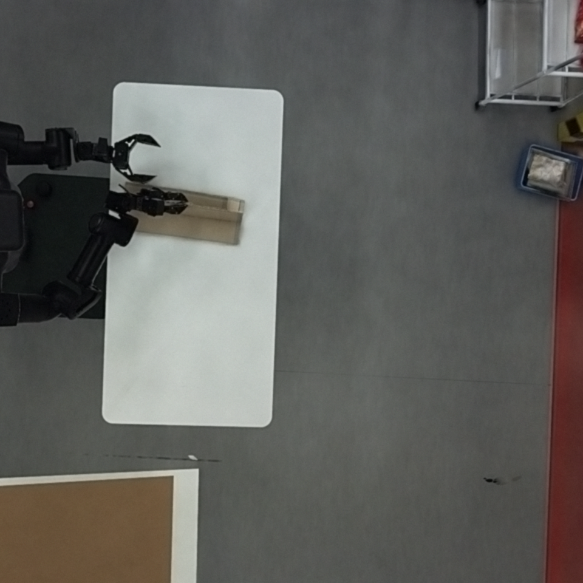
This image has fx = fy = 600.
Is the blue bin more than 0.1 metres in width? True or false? True
